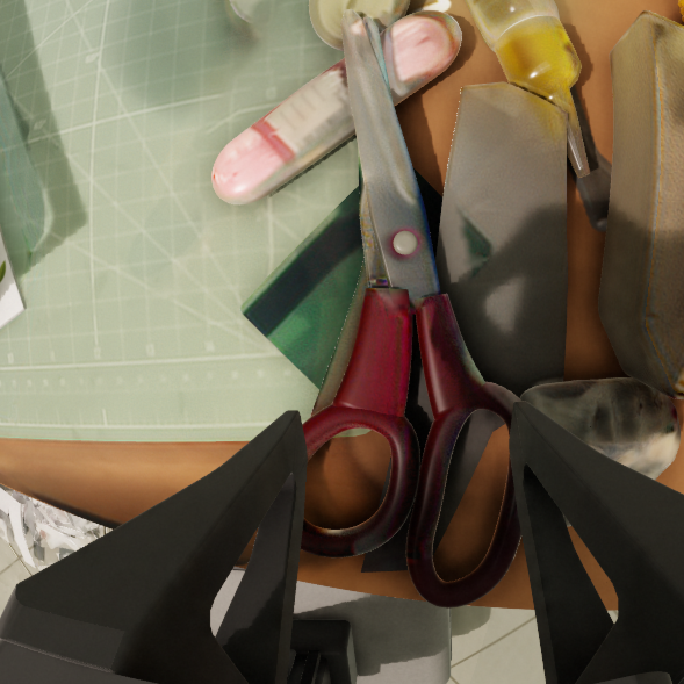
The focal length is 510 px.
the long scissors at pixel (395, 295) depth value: 0.169 m
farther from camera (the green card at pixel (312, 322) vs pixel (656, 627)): The green card at pixel (312, 322)
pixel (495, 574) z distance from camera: 0.170 m
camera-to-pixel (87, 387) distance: 0.195 m
